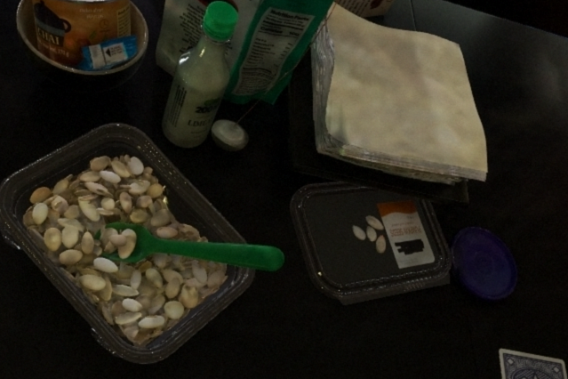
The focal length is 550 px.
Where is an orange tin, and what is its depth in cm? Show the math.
Position in the image: (78, 23)
Edges: (34, 20), (129, 6)
Apparent span = √((129 − 34)² + (20 − 6)²) = 96 px
Actual span ≈ 8.3 cm
Depth = focal length × actual span / apparent span = 550 × 8.3 / 96 = 47.6 cm
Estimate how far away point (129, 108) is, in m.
0.563
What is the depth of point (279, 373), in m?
0.499
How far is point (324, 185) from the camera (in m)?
0.599
